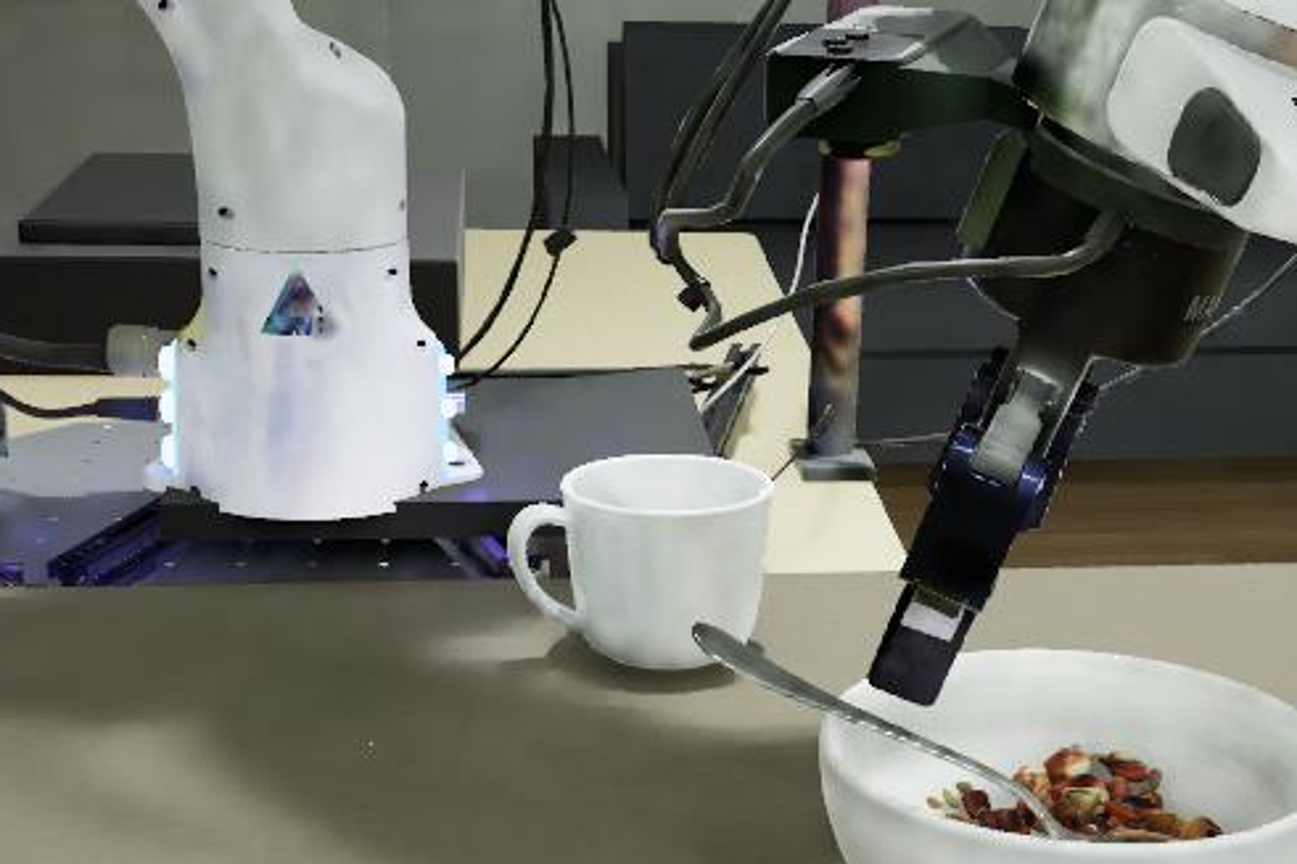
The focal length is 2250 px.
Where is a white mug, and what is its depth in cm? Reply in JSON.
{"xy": [643, 524], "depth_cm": 92.0}
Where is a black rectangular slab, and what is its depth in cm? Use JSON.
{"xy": [96, 204], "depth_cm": 173.5}
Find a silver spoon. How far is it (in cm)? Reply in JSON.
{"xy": [836, 706], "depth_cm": 72.6}
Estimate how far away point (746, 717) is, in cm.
91.2
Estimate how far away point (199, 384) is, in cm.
121.0
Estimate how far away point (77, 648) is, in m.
0.971
